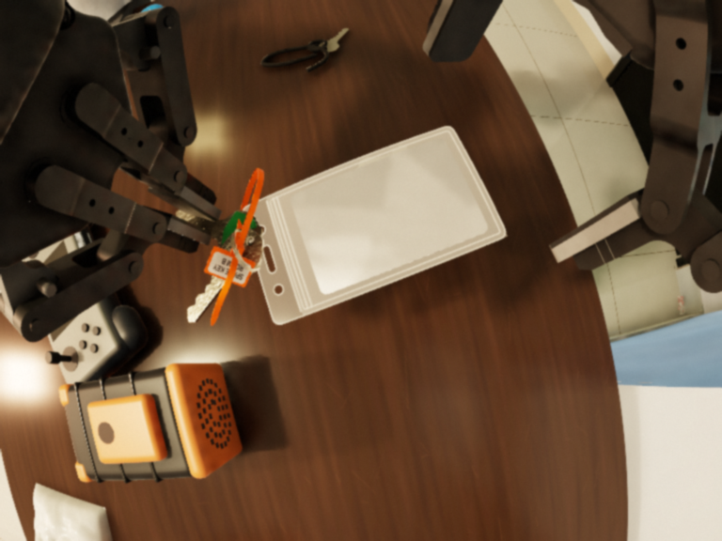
Prompt: Which one's nearer, the spot at pixel (643,233) or the spot at pixel (384,303)?
Response: The spot at pixel (643,233) sits closer.

Prompt: Is the spot at pixel (382,27) located more distant from the camera compared to the spot at pixel (183,356)? Return a boolean.
Response: True

Prompt: How far do you reckon the spot at pixel (615,377) is from the spot at pixel (175,316) (inches)?
Response: I'd say 17 inches.

